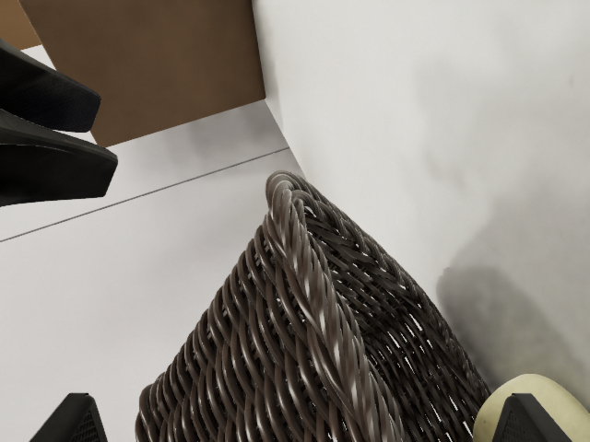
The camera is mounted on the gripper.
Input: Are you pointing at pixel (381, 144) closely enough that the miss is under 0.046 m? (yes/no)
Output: No
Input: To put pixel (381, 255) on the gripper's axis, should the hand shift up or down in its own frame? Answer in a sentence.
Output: In the gripper's frame, pointing straight at pixel (381, 255) requires the gripper to move down.
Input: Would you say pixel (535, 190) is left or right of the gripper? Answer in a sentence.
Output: Relative to my fingers, pixel (535, 190) is on my right.
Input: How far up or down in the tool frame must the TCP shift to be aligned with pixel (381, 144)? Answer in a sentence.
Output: For the arm to point straight at pixel (381, 144), its up/down shift in the tool frame is 0.022 m down.
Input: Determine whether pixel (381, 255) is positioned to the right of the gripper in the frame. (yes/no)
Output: Yes
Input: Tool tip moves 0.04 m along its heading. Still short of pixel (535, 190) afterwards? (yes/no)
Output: Yes
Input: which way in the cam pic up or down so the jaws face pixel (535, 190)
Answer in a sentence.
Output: Seen from the hand camera, aiming at pixel (535, 190) calls for a shift up.
